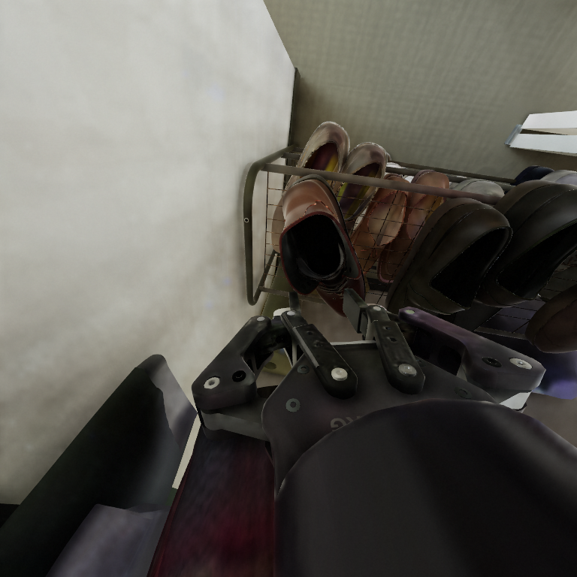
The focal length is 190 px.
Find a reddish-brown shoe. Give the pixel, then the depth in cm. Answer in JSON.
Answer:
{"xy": [320, 268], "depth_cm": 38.4}

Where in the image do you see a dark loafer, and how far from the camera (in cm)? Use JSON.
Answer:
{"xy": [449, 252], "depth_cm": 28.8}

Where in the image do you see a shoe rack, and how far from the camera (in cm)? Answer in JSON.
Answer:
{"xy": [445, 192], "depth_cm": 31.0}

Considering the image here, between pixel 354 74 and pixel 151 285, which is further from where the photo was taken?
pixel 354 74

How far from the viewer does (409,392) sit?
6.9 cm

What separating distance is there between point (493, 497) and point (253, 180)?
0.33 m

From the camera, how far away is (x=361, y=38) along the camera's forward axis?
21.66 inches

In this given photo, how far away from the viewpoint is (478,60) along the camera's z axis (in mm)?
545

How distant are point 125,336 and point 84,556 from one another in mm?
96

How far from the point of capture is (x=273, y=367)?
0.59 m

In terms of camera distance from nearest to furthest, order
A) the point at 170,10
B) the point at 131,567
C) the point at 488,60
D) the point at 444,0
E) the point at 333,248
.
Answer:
the point at 131,567 < the point at 170,10 < the point at 333,248 < the point at 444,0 < the point at 488,60

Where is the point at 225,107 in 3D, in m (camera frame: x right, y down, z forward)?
(-0.067, -0.193, 0.208)

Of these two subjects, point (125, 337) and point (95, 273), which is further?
point (125, 337)

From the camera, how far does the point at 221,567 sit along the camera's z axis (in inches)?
2.41

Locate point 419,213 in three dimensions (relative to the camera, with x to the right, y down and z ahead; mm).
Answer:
(336, -192, 498)

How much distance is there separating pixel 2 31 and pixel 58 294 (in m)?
0.09

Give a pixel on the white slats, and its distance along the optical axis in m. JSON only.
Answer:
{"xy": [536, 144], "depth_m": 0.556}

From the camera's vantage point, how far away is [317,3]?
0.52 m

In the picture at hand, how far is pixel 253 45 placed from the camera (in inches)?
9.80

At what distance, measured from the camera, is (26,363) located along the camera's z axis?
0.271 ft

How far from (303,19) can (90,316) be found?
2.944 ft
